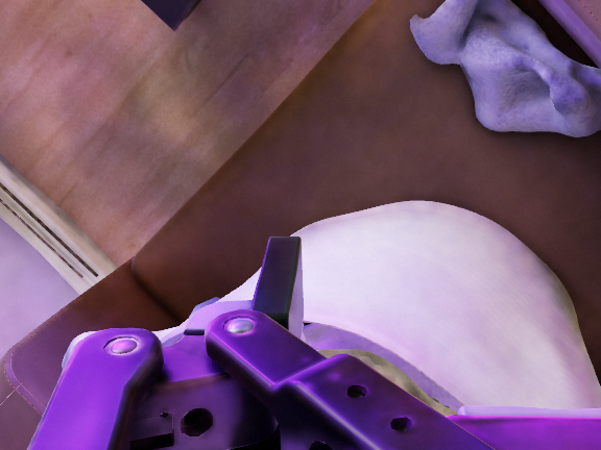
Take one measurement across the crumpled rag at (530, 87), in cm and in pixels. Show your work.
True span ≈ 19.0 cm
Endpoints: (432, 14), (592, 134)
Span in the image = √((592 − 432)² + (134 − 14)²) = 200 px
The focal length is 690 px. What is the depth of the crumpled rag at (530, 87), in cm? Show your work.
Depth = focal length × true span ÷ span in the image = 690 × 19.0 ÷ 200 = 65.5 cm
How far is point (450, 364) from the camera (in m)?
0.44
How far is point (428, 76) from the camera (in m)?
0.71
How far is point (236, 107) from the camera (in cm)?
123.5
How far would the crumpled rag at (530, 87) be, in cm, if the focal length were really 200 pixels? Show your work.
Depth = focal length × true span ÷ span in the image = 200 × 19.0 ÷ 200 = 19.0 cm
